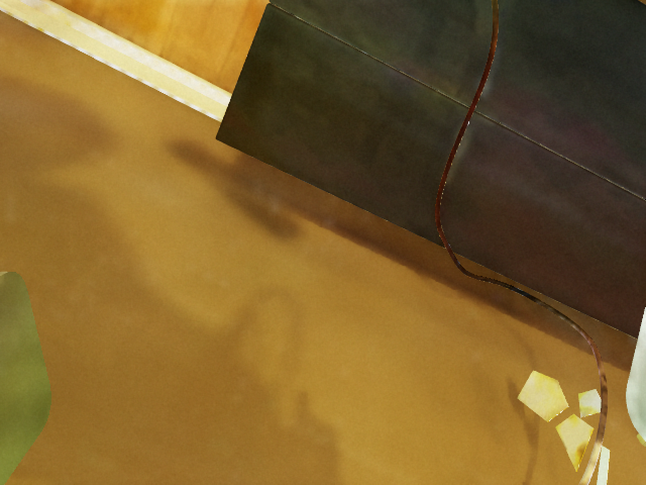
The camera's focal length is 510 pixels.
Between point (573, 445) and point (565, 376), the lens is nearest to point (573, 445).
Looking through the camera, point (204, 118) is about 98 centimeters away.
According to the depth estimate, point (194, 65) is 105 centimeters from the camera.
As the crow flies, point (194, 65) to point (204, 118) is 15 centimeters.
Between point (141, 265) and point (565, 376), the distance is 67 centimeters.
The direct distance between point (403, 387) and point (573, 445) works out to 18 centimeters.
